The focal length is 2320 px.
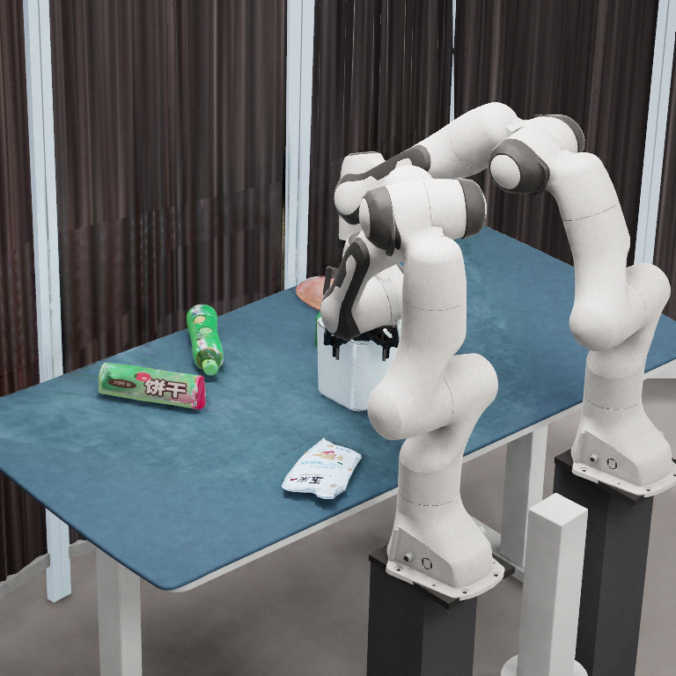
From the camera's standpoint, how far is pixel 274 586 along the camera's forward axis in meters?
5.36

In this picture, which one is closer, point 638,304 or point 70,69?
point 638,304

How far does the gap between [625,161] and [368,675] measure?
1.85m

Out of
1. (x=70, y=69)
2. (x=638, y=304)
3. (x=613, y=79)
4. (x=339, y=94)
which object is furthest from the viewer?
(x=613, y=79)

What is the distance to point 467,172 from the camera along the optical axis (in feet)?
14.52

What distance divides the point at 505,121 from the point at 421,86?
1030 millimetres

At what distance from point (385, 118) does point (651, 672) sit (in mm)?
1377

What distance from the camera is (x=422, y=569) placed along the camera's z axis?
13.583 feet

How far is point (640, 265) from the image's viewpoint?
4.39m

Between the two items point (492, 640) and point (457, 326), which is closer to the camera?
point (457, 326)

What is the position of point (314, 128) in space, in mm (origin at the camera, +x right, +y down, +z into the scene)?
(-51, -461, 5097)

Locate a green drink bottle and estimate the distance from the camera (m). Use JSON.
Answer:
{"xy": [199, 315], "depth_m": 4.871}

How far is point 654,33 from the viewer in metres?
5.57

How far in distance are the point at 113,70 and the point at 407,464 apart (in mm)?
1184

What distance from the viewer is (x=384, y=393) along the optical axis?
3.97m

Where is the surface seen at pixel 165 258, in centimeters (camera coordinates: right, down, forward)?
(-37.3, -17.3, 504.0)

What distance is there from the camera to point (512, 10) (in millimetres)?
5405

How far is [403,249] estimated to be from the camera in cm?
393.8

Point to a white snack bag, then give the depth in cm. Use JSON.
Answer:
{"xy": [334, 469], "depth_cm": 441.2}
